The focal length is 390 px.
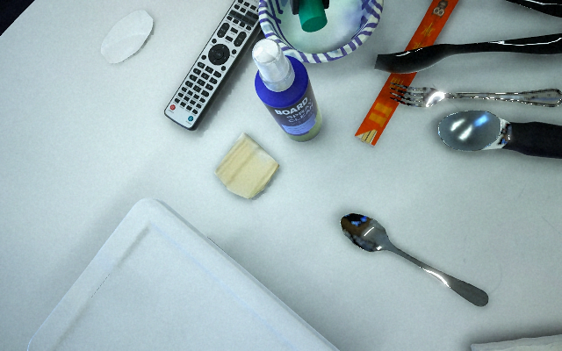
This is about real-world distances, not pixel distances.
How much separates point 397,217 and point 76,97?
0.473 m

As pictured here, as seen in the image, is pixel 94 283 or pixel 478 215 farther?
pixel 478 215

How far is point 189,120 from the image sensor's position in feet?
1.625

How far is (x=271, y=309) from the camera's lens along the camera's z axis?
340 mm

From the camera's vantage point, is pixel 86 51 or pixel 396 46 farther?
pixel 86 51

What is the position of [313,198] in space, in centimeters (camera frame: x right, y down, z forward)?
(3.9, 2.8, 46.9)

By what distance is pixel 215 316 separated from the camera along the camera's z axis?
35.0cm

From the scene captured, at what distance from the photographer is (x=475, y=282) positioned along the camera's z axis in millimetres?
420

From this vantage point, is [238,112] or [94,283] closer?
[94,283]

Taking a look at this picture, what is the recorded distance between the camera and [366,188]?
45.9 cm

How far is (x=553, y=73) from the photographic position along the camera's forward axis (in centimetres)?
43.7

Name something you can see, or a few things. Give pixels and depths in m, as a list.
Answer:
- green cylinder [314,11]: 0.419 m
- remote control [219,63]: 0.498 m
- silver spoon [371,241]: 0.446 m
- spray bottle [294,123]: 0.401 m

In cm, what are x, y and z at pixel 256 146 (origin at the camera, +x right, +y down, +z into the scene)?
(-3.0, -3.6, 48.6)

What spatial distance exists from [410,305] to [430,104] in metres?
0.231

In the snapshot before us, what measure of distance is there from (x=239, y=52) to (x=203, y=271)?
0.930ft

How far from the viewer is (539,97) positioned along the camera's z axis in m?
0.433

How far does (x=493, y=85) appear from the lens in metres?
0.448

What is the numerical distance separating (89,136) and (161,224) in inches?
10.08
